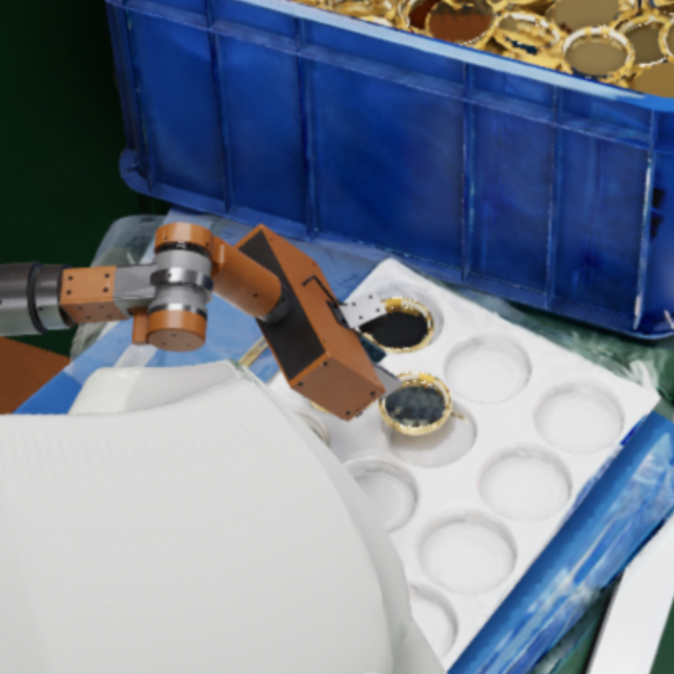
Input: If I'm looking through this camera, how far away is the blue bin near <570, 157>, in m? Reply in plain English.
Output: Seen from the camera, the blue bin near <570, 157> lies at a depth of 2.03 metres.
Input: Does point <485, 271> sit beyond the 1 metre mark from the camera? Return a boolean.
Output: true
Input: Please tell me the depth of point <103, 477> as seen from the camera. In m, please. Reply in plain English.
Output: The estimated depth of point <103, 477> from the camera is 1.40 metres.
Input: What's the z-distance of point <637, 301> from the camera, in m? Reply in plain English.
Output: Point <637, 301> appears at a camera distance of 2.11 metres.
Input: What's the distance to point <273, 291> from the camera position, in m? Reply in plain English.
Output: The camera is separated from point <273, 291> by 1.87 metres.
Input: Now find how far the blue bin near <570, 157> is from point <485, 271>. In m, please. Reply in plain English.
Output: distance from point <485, 271> to the blue bin near <570, 157> is roughly 0.20 metres
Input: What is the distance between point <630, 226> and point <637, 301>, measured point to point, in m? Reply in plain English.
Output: Straight-line distance, point <630, 226> to point <637, 301>: 0.08 metres.
